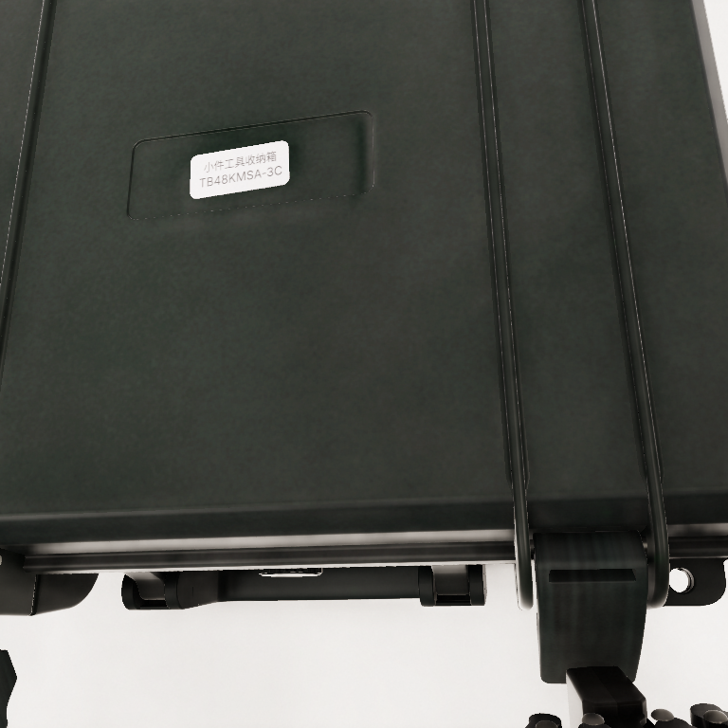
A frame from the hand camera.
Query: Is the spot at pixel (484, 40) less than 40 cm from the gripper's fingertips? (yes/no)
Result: yes
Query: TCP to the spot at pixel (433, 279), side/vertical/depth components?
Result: 3.8 cm left / 10.5 cm up / 0.6 cm forward
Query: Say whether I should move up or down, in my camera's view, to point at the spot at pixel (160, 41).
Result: up
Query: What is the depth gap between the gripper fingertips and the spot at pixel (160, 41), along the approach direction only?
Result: 4.5 cm
